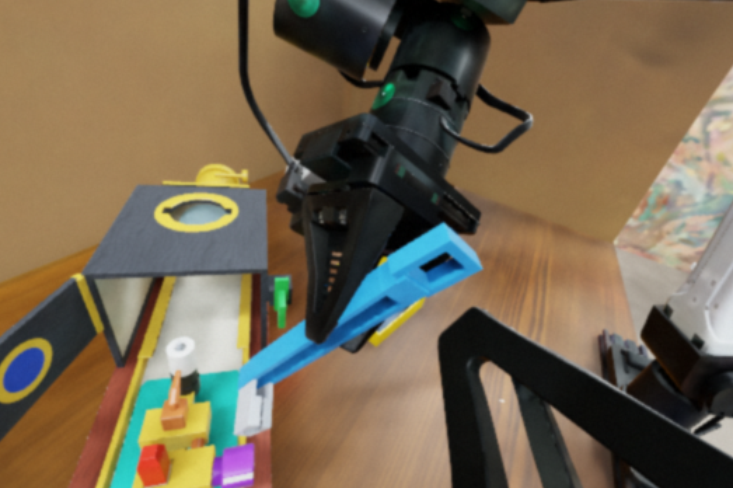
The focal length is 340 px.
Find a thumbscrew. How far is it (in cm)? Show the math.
Pixel: (229, 476)
Endpoints: (213, 468), (253, 468)
Size in pixels = 253 - 213 = 40 px
Physical size ≈ 2.7 cm
Depth = focal length · physical size / size in pixels = 340 · 2.7 / 40 = 23.0 cm
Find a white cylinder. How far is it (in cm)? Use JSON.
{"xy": [188, 354], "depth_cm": 26.3}
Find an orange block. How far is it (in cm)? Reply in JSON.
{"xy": [168, 418], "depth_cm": 24.2}
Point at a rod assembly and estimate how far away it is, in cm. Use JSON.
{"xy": [181, 484], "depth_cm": 21.0}
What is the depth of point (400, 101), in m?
0.182
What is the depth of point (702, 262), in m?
0.306
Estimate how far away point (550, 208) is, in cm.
88.0
